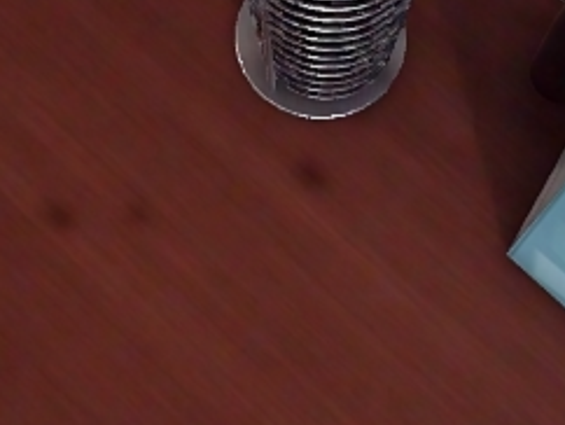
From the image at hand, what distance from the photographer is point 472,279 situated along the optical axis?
23.96 inches

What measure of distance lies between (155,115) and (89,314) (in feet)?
0.34

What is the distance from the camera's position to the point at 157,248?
24.07 inches

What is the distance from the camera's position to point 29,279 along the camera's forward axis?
60.8 centimetres

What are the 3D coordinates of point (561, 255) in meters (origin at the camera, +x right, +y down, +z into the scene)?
(0.122, 0.019, 0.554)

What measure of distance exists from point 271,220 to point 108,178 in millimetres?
82

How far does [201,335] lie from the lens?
1.973 ft

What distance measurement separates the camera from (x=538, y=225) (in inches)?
21.52

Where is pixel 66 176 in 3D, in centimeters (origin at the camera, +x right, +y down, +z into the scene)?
(-10.5, -1.7, 62.0)

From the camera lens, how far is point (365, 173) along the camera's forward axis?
621 millimetres

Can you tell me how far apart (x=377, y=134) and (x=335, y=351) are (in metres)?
0.11

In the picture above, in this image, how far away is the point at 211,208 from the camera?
0.62 m

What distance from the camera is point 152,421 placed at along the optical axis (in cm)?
59.1

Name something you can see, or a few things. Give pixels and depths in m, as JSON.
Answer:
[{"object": "tissue box", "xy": [549, 244], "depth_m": 0.553}, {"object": "metal wire holder", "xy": [328, 106], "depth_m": 0.625}]
